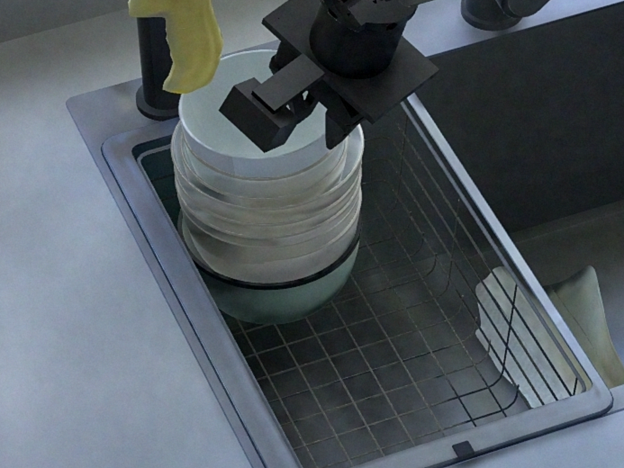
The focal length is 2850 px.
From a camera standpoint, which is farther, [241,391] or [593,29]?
[593,29]

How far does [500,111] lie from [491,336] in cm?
17.5

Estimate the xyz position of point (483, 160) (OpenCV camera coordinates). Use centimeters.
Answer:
(13.5, -5.7, 223.5)

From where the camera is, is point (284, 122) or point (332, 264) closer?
point (284, 122)

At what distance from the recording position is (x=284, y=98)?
182.0 centimetres

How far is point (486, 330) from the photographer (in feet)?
7.276

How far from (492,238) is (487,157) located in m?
0.086

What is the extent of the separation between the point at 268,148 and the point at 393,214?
1.396 feet

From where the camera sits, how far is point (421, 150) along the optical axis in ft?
7.221

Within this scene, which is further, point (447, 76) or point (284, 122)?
point (447, 76)

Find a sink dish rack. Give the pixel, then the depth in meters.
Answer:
(597, 398), 1.881 meters

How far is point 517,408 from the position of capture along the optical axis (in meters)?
2.166

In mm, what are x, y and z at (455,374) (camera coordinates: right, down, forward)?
(110, 108, 2192)

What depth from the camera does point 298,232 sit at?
1.986 m

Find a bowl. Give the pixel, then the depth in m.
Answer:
(204, 200), 1.981 m

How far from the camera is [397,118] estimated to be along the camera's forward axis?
2.168 metres

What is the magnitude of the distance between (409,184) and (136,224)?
11.34 inches

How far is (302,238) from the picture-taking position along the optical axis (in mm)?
1992

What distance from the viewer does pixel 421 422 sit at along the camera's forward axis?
215.8 centimetres
